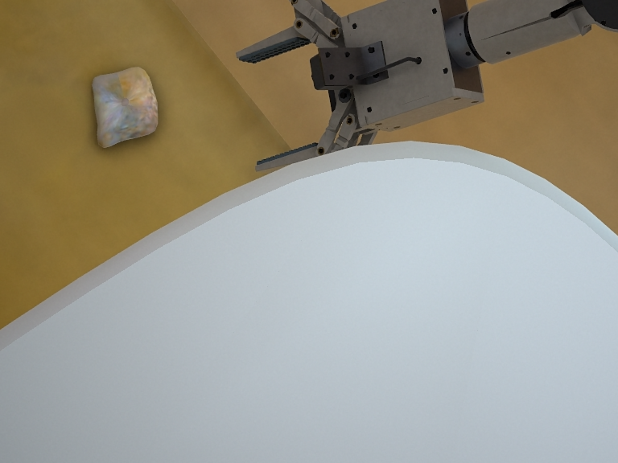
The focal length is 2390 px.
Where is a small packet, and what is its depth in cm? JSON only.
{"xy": [128, 117], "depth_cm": 178.5}
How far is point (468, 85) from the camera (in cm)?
164.7
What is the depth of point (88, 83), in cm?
180.8
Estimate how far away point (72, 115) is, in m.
1.802
